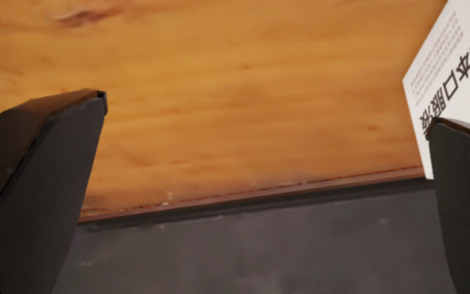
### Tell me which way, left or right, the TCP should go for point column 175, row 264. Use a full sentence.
To grasp point column 175, row 264, the jaws have to slide left.

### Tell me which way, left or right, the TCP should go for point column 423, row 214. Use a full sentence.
To grasp point column 423, row 214, the jaws have to slide right.

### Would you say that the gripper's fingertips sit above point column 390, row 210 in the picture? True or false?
True.

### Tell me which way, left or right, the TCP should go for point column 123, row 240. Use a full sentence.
To grasp point column 123, row 240, the jaws have to slide left.

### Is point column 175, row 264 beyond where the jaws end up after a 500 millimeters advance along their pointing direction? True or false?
False.

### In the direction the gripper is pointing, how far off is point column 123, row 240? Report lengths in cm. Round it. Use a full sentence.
The forward offset of point column 123, row 240 from the gripper's fingertips along the approach axis is 26 centimeters.

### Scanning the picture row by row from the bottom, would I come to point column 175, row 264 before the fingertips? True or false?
True.

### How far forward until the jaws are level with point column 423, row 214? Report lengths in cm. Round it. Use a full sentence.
Ignoring sideways offset, point column 423, row 214 is ahead of the fingertips along the approach axis by 24 centimeters.

